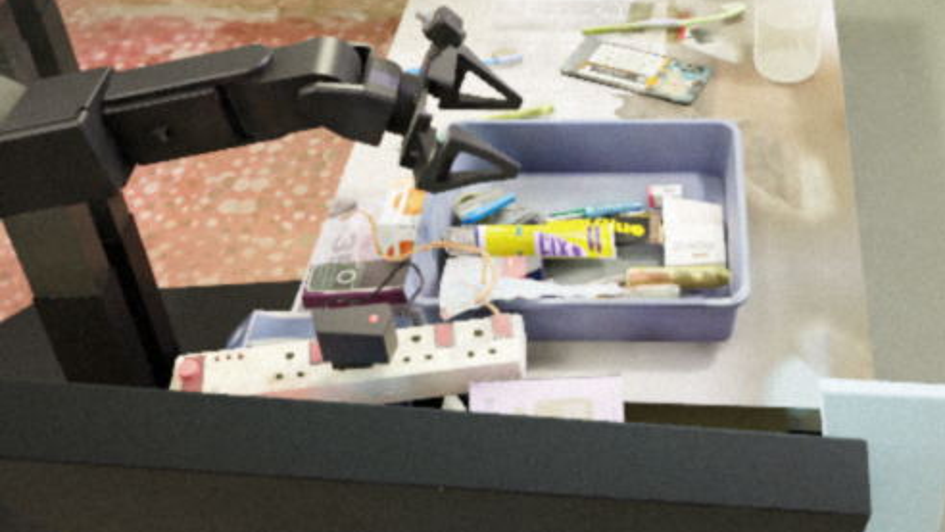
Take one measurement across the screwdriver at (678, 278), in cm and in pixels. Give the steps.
True size ≈ 11.2 cm
Endpoints: (605, 278), (729, 278)
Size in pixels = 729 - 605 = 124 px
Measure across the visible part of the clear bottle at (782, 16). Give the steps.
True size ≈ 7.1 cm
Endpoints: (755, 15), (821, 18)
Size in pixels = sqrt((821 - 755)^2 + (18 - 15)^2) = 66 px
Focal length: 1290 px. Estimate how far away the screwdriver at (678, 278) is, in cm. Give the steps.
Distance from the camera = focal length * true size / size in pixels = 1290 * 11.2 / 124 = 116.5 cm
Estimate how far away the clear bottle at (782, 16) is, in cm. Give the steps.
Distance from the camera = focal length * true size / size in pixels = 1290 * 7.1 / 66 = 138.8 cm
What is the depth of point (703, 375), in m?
1.095
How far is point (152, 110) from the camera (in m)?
1.118
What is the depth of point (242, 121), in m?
1.141
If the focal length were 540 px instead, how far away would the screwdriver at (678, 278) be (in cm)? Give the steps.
Distance from the camera = focal length * true size / size in pixels = 540 * 11.2 / 124 = 48.8 cm
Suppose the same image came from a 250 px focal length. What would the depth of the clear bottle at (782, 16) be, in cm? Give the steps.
Distance from the camera = focal length * true size / size in pixels = 250 * 7.1 / 66 = 26.9 cm
